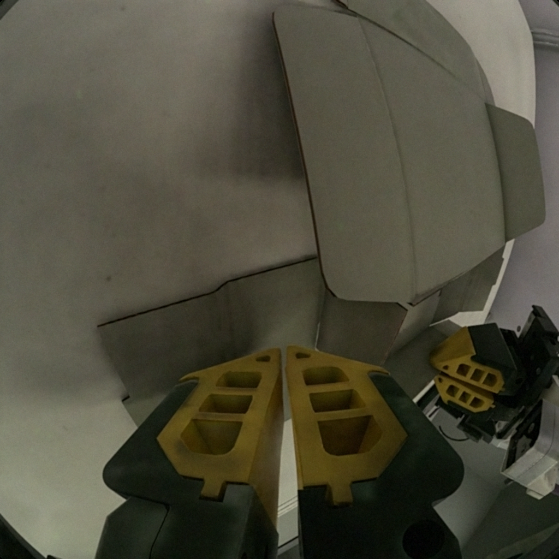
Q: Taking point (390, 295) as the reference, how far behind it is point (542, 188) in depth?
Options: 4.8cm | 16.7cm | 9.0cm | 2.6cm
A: 4.8cm
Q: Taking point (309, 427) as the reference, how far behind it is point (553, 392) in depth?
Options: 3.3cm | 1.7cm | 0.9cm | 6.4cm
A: 6.4cm
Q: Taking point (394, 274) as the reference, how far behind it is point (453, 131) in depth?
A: 2.0cm
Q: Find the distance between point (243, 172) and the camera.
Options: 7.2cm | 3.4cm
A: 7.2cm
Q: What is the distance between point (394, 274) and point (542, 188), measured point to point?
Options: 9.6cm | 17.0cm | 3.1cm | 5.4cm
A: 17.0cm
